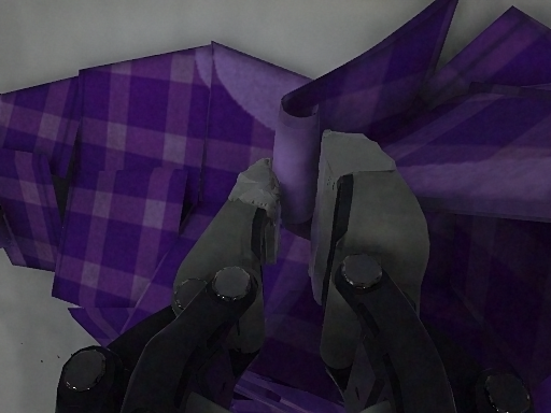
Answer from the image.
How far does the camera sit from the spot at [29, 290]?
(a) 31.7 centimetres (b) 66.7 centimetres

a

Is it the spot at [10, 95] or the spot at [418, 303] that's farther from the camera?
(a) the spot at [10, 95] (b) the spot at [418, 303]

a

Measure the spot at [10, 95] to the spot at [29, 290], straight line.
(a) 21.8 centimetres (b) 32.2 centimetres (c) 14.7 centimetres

c

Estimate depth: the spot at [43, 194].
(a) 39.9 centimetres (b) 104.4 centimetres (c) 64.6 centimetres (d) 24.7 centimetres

d

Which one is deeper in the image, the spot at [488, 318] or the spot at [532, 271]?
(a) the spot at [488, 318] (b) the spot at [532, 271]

a

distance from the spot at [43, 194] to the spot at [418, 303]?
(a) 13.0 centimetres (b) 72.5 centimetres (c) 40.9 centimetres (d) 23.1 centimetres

d

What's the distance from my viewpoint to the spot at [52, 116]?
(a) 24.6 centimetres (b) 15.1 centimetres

a

